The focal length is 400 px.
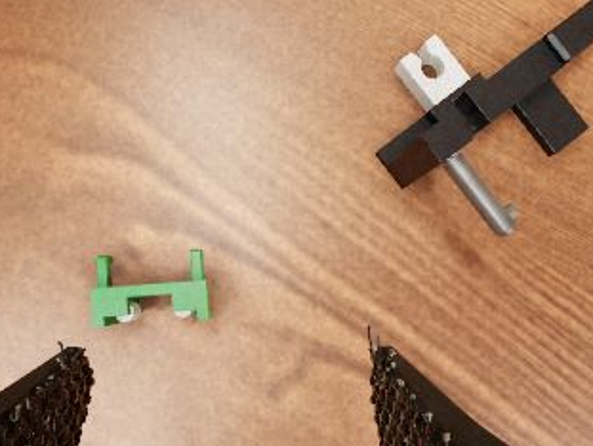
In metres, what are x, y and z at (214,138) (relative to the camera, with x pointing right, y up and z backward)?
(-0.049, 0.047, -0.235)

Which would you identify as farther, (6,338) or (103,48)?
(103,48)

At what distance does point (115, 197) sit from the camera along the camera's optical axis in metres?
0.22

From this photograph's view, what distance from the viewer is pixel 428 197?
0.800 feet

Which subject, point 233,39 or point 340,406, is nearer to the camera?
point 340,406

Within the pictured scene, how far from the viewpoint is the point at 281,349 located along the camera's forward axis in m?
0.22

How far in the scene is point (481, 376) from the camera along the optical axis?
22.9 centimetres

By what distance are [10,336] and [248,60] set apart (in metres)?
0.21

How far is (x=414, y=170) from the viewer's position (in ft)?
0.71

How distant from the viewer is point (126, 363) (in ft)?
0.68

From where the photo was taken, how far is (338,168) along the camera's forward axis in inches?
9.48

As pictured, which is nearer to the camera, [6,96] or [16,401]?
[16,401]

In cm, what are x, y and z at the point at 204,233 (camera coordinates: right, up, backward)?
(-5.3, -0.7, -22.5)

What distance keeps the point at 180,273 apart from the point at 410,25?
200 millimetres

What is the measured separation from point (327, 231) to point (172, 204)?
0.295 feet

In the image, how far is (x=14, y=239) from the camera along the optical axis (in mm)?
212

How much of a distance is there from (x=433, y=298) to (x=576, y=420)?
0.11m
